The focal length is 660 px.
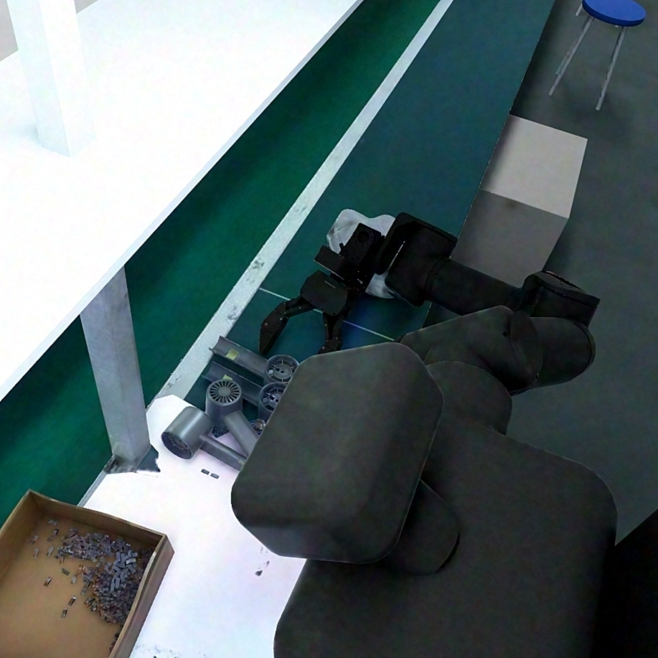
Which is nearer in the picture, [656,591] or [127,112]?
[656,591]

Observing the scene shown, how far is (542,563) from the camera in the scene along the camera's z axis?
473 millimetres

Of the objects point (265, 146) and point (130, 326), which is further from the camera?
point (265, 146)

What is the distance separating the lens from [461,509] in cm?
49.8

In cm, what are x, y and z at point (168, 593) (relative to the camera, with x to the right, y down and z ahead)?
(-22.4, 37.0, 92.3)

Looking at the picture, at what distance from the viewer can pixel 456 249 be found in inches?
94.69

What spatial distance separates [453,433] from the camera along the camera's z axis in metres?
0.54

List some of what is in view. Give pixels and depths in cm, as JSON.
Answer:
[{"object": "cardboard box", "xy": [2, 596], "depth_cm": 88.8}]

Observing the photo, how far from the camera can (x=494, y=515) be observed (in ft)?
1.63

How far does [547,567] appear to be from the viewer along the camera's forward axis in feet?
1.55

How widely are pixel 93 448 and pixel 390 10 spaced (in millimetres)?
1817

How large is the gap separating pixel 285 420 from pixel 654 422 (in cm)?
205.8

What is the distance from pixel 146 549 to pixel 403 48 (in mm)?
1709

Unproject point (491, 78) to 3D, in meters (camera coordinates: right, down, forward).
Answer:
(0.489, -0.752, 2.007)

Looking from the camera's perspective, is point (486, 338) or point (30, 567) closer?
point (486, 338)

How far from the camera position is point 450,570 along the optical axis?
46.7 centimetres

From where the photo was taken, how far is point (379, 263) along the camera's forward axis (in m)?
1.08

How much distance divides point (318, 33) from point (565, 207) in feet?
5.15
